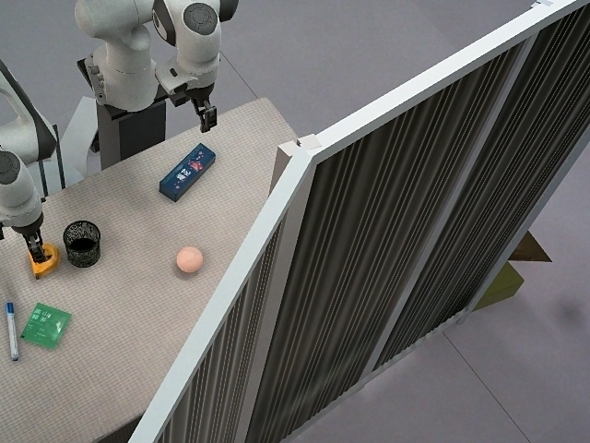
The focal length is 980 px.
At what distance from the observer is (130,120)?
8.464 ft

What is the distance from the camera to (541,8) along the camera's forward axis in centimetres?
148.3

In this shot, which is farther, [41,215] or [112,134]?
[112,134]

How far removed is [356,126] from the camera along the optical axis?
133.0 centimetres

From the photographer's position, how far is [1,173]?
6.346 feet

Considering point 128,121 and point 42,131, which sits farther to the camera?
point 128,121

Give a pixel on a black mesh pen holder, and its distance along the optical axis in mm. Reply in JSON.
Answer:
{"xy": [77, 255], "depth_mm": 2268}

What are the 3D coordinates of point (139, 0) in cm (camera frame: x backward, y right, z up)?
(-226.3, -36.0, 51.1)

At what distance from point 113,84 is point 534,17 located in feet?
4.299

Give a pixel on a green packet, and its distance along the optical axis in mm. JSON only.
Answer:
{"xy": [43, 316], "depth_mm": 2250}

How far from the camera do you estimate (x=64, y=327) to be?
224.4 centimetres

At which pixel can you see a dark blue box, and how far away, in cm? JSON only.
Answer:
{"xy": [179, 182], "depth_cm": 243.8}

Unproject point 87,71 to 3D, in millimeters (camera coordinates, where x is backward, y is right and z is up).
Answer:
(-2598, -553, 398)

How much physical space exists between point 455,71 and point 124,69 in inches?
48.47

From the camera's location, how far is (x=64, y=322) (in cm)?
225.0

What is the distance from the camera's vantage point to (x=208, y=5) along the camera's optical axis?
1945 mm

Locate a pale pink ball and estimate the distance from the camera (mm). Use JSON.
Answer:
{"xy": [188, 255], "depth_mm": 2316}

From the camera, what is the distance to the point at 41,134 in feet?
6.632

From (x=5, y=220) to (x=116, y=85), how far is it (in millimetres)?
585

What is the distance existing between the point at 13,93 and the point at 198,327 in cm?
99.6

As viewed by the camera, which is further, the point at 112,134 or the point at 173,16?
the point at 112,134
